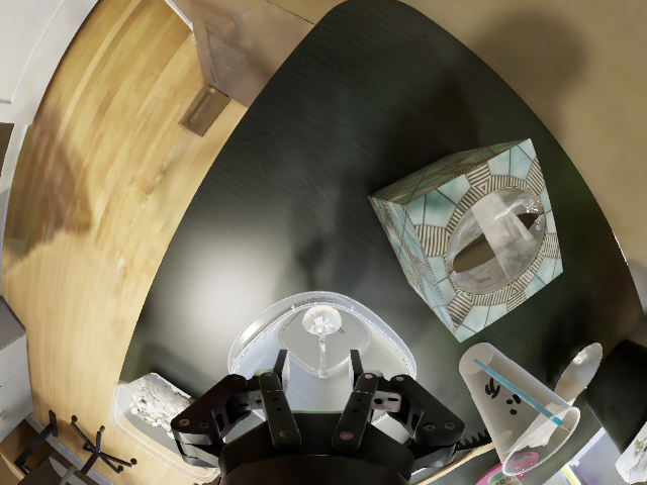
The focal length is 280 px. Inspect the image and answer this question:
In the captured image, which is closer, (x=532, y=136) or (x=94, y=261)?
(x=532, y=136)

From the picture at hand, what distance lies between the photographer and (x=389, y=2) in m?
0.240

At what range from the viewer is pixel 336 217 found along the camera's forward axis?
29.2 cm

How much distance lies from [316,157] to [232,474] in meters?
0.270

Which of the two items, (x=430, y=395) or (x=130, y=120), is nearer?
(x=430, y=395)

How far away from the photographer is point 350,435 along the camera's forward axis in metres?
0.097

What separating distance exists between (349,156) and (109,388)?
6.157 feet

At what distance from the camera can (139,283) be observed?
3.434ft

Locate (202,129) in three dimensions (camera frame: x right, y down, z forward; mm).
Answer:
(-448, -418, 918)

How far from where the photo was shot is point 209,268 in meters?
0.303

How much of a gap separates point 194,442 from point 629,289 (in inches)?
28.24

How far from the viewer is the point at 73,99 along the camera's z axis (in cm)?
86.2

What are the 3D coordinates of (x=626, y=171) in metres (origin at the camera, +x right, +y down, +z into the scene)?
(0.380, -0.089, 0.195)

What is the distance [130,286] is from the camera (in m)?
1.050

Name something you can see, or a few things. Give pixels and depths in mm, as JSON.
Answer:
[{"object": "patterned tissue box", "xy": [450, 228], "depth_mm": 162}, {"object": "wooden spoon", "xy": [441, 473], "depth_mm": 382}, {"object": "clear plastic container", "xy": [144, 440], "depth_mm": 298}, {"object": "silver metal bowl", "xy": [572, 372], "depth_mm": 325}, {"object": "tall plastic cup", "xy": [529, 425], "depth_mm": 164}]

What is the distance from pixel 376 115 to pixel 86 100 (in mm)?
1425

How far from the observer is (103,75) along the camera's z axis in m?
0.849

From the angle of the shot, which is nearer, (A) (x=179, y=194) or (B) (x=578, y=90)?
(B) (x=578, y=90)
